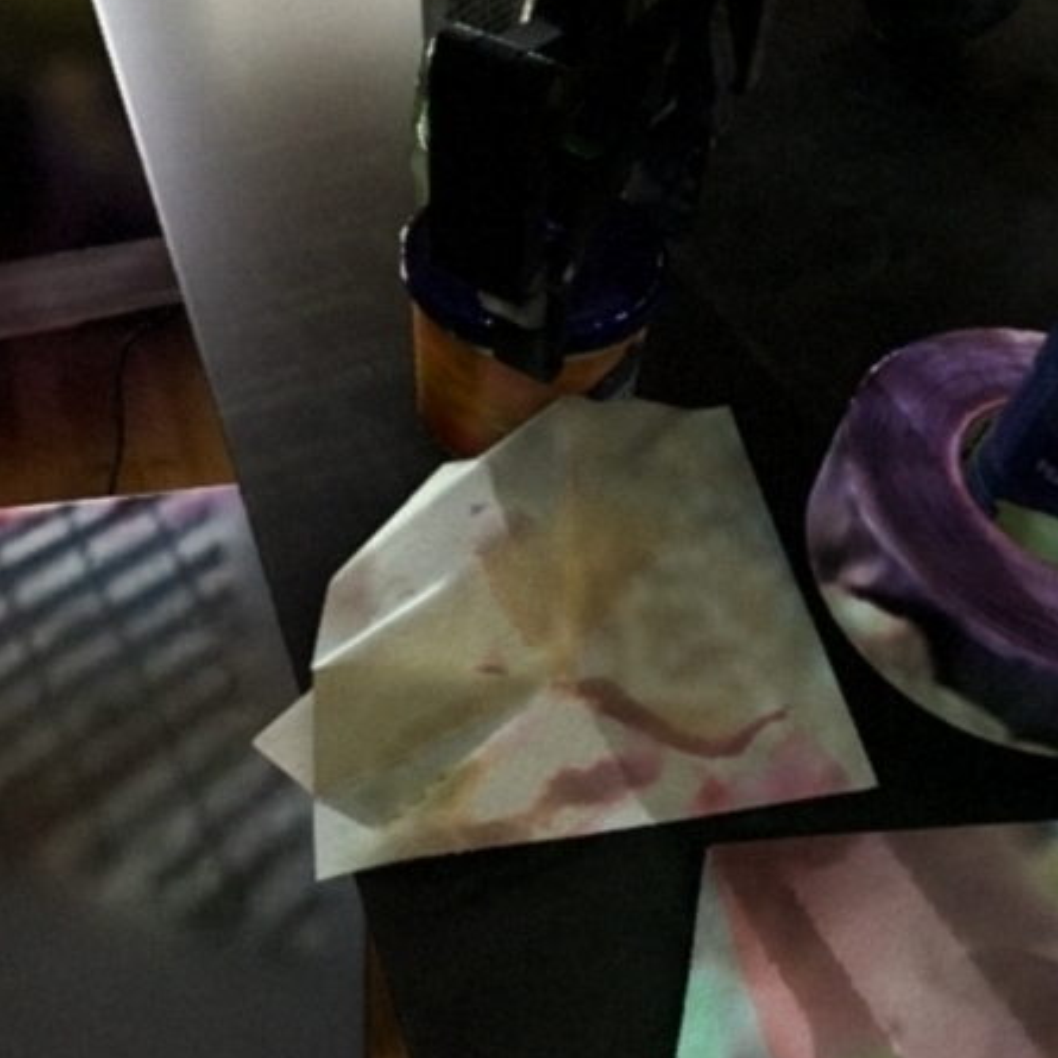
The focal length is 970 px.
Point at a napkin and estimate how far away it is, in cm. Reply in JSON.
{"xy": [490, 652], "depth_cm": 29.2}
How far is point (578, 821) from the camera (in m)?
0.28
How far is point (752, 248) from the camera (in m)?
0.46
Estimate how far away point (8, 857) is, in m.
0.54
